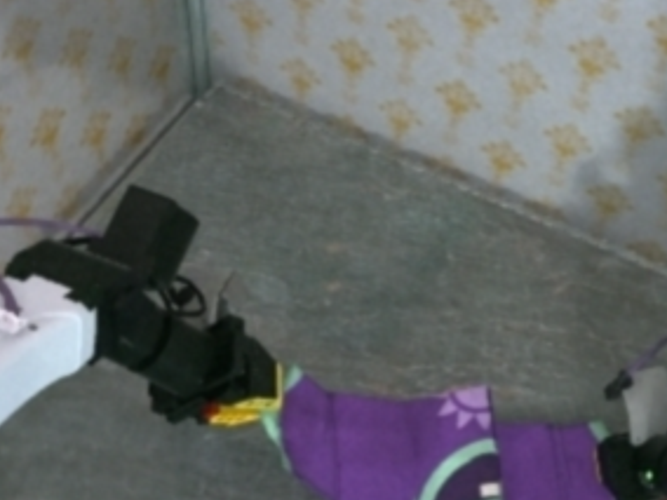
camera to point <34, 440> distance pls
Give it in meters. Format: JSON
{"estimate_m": 1.020}
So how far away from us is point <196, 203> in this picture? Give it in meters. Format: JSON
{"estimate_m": 1.228}
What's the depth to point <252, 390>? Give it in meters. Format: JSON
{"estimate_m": 0.828}
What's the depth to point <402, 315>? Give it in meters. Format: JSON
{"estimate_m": 1.134}
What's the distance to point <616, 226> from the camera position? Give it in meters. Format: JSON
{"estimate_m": 1.236}
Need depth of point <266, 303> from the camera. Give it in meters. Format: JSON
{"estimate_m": 1.137}
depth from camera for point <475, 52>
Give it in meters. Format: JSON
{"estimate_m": 1.162}
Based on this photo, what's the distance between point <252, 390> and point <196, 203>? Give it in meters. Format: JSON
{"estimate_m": 0.445}
